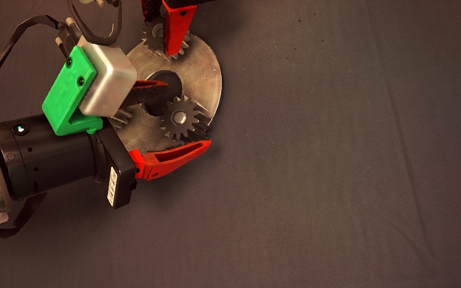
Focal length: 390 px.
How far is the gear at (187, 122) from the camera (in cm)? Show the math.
True size: about 4.6 cm
Endpoints: (165, 108), (206, 135)
Size in the image = sqrt((206 - 165)^2 + (135 - 108)^2) = 49 px
Depth = focal length * true size / size in the image = 390 * 4.6 / 49 = 36.6 cm
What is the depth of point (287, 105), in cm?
35.9
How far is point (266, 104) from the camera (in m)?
0.367
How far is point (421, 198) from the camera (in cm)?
30.1
